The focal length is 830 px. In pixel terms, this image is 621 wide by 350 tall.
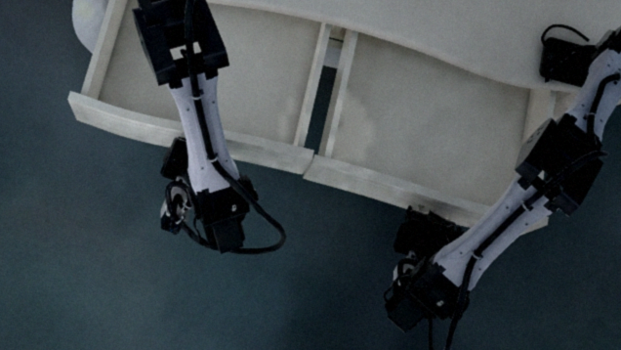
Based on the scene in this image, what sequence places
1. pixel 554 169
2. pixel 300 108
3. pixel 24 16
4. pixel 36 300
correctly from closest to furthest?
pixel 554 169
pixel 300 108
pixel 36 300
pixel 24 16

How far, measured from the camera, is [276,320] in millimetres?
1996

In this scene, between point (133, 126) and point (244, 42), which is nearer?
point (133, 126)

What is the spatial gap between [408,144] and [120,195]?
0.83 m

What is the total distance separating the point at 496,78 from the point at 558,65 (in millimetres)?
104

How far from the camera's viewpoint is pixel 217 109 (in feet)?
3.42

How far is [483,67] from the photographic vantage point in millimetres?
1384

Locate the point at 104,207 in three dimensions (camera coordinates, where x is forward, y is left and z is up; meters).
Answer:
(1.992, 0.496, -0.079)

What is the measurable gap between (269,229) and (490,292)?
0.57 m

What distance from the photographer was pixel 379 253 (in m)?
2.07

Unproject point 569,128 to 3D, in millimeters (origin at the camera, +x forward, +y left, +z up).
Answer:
(1147, -355, 64)

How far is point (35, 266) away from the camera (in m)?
1.94

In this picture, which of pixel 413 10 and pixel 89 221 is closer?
pixel 413 10

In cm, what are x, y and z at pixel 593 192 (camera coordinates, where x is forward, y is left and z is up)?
(219.0, -73.8, -4.5)

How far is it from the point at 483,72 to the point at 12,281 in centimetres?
119.6

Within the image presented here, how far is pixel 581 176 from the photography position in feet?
3.56

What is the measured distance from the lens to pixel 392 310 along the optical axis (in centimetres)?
126.2

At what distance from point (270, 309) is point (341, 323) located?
174mm

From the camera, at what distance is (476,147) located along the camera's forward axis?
1.50 m

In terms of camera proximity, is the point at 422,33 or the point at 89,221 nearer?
the point at 422,33

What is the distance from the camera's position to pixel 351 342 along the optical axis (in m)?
2.01

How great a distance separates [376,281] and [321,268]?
0.457ft

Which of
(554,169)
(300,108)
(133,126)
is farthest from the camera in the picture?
(300,108)
